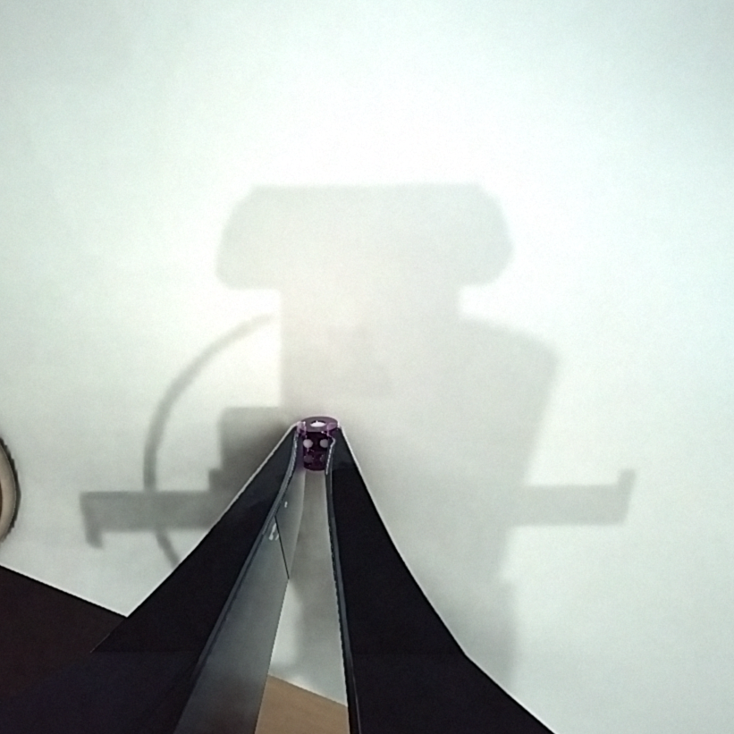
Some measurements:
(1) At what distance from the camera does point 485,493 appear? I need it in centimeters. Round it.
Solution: 12 centimeters
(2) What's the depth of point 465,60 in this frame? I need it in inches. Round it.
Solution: 4 inches
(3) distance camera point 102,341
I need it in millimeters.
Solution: 105 millimeters
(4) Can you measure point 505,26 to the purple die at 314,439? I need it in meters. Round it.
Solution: 0.12 meters
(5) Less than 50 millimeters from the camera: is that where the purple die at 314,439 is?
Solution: no
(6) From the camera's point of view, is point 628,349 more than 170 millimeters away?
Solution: no
